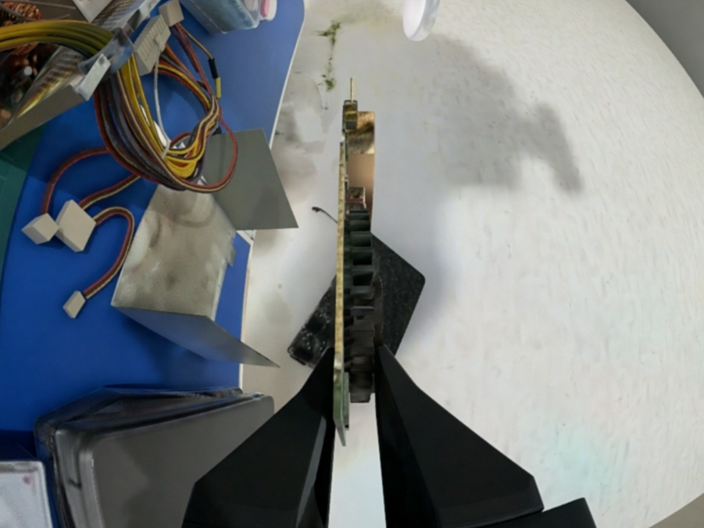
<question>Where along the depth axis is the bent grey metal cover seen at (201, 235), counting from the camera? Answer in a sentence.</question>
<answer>Its depth is about 27 centimeters.</answer>
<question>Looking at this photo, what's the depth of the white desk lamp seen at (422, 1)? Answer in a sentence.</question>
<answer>That's 27 centimeters.</answer>
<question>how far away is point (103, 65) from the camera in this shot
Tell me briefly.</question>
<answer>About 6 centimeters from the camera.</answer>
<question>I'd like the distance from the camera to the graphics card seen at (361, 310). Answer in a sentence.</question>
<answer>It's roughly 9 centimeters from the lens.</answer>
